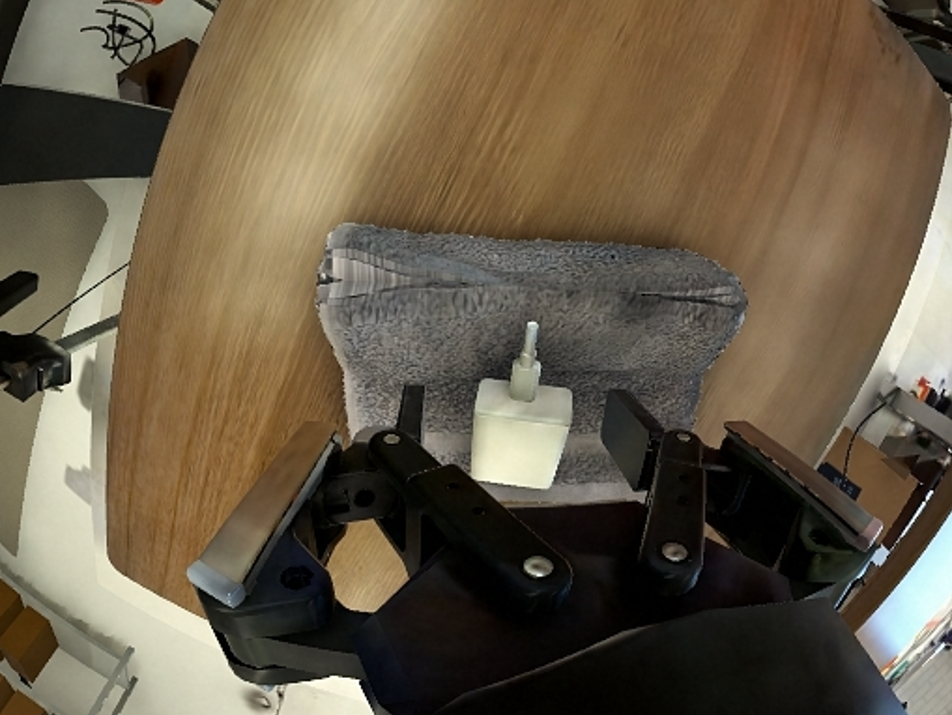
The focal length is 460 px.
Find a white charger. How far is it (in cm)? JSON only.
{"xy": [532, 422], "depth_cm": 16.6}
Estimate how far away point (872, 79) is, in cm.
15.8
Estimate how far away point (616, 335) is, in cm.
17.5
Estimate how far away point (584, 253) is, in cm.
18.1
